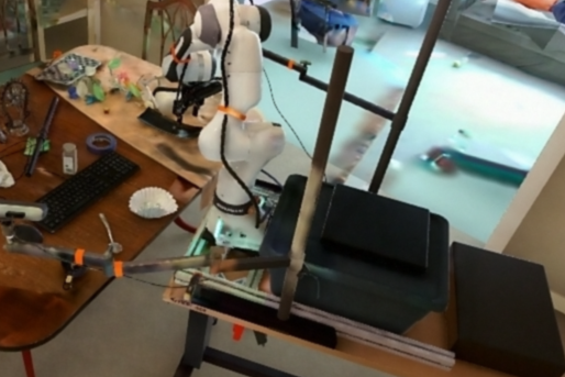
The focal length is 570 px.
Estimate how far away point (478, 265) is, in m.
1.789
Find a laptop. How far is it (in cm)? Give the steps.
Pixel: (353, 221)
Opposite edges: (327, 213), (428, 242)
Apparent size = sqrt((428 - 327)**2 + (242 - 213)**2) = 105 px
True size ~ 29.9 cm
Distance = focal length * true size / apparent size = 570 * 29.9 / 105 = 162.3 cm
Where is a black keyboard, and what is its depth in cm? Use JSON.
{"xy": [97, 187], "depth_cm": 195.7}
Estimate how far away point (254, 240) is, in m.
1.760
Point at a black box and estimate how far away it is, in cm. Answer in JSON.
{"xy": [517, 322], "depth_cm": 162.8}
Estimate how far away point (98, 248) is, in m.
1.769
